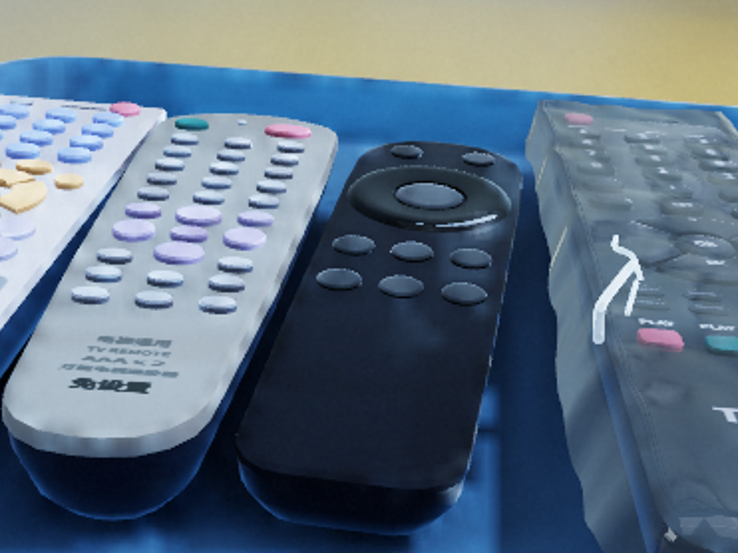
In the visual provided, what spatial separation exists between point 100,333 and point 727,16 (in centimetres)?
44.9

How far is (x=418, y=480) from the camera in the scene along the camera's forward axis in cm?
17.1

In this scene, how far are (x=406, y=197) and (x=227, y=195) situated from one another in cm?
4.1

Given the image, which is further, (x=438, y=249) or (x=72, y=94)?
(x=72, y=94)

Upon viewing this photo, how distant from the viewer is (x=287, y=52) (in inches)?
17.99

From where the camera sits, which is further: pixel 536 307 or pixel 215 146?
pixel 215 146

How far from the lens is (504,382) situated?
230 mm

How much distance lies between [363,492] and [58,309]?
65 millimetres

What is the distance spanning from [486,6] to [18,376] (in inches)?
16.21

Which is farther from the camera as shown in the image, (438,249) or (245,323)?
(438,249)

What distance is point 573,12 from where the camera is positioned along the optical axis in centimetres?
55.3

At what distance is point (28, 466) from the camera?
173 millimetres

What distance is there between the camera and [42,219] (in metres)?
0.241

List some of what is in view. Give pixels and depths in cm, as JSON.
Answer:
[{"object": "dark grey remote", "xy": [691, 436], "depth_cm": 16.2}]

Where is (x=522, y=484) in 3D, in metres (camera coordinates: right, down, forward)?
(0.026, 0.035, 0.199)

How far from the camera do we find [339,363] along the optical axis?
20.1 centimetres

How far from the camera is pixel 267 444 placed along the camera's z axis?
178 millimetres

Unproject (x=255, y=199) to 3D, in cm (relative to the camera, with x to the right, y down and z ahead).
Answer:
(-2.3, -1.6, 24.9)
